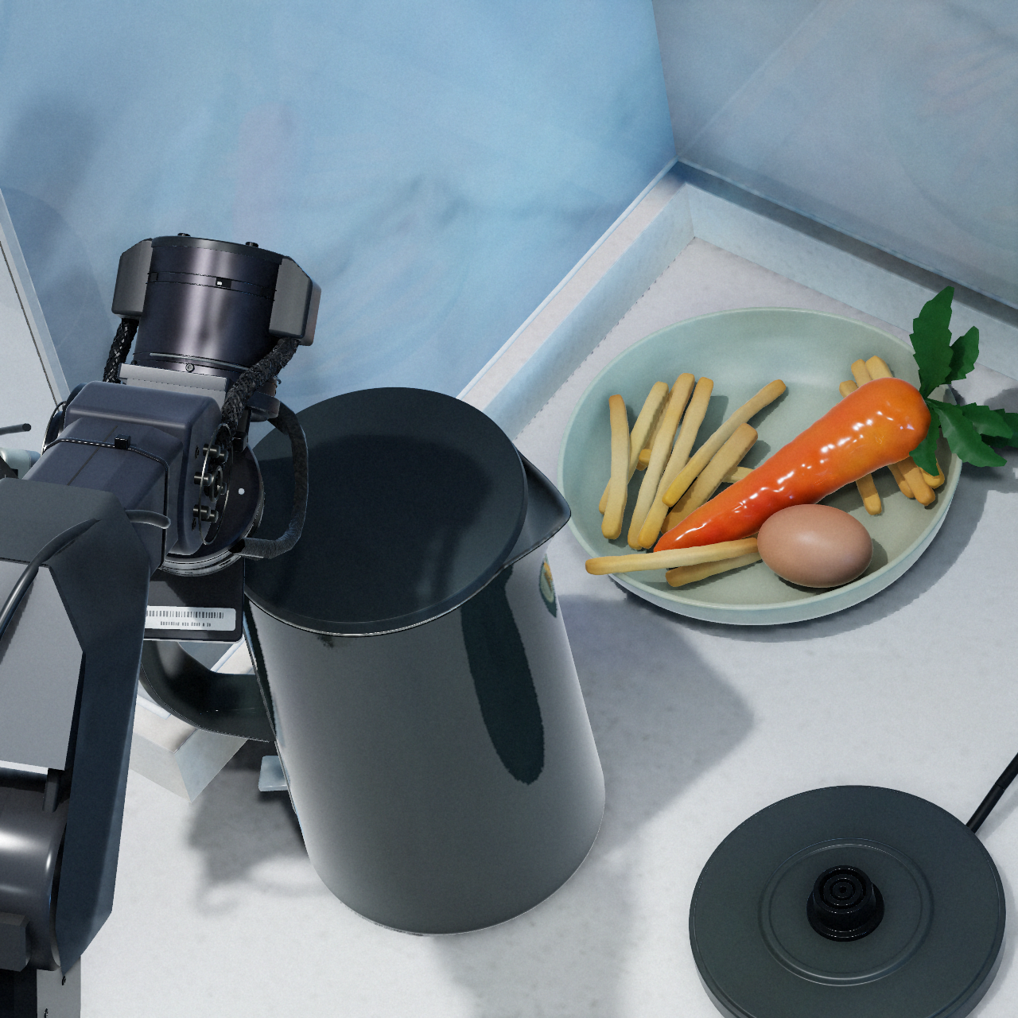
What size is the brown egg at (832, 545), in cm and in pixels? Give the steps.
Physical size ≈ 5.4 cm
Endpoints: (757, 545), (873, 545)
Size in pixels = 873 - 757 = 116 px
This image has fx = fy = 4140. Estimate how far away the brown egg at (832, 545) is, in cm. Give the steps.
Depth = focal length · physical size / size in pixels = 4140 · 5.4 / 116 = 192.7 cm
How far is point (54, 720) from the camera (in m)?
1.349
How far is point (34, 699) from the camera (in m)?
1.350
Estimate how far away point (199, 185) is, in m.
1.767
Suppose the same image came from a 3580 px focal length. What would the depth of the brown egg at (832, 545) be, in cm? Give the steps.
Depth = focal length · physical size / size in pixels = 3580 · 5.4 / 116 = 166.7 cm
